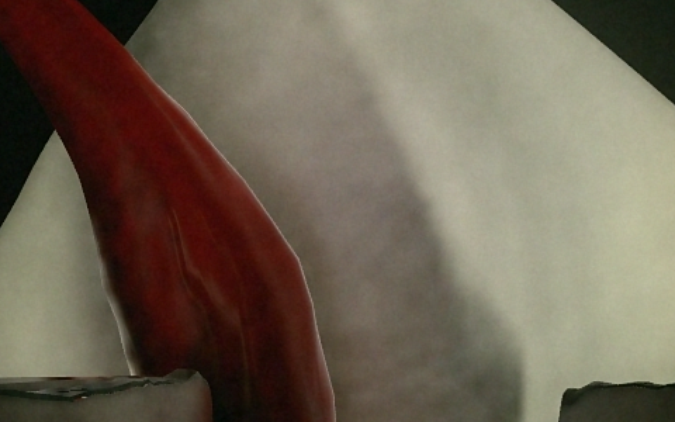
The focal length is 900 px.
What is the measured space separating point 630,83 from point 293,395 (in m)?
0.060

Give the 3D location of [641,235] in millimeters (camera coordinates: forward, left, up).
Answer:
(116, -39, -3)

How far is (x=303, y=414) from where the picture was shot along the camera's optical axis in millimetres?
110

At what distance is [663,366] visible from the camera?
0.122 m

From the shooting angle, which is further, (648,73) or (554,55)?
(648,73)

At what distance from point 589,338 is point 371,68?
1.83 inches

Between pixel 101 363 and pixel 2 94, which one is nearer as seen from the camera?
pixel 101 363

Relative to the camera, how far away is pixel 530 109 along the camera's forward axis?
0.390 feet

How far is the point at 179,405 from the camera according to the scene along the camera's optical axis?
0.082m

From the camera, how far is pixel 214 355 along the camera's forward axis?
106mm

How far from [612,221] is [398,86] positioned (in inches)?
1.31

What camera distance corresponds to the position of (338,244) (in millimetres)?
123

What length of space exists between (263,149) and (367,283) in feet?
0.081

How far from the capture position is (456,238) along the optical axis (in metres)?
0.119

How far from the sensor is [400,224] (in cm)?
12.1

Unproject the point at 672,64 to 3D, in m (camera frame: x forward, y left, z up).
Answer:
(0.208, -0.077, 0.034)

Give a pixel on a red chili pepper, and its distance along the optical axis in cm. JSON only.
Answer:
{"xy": [206, 282], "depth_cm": 10.6}

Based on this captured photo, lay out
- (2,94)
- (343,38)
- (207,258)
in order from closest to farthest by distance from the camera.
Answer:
(207,258)
(343,38)
(2,94)
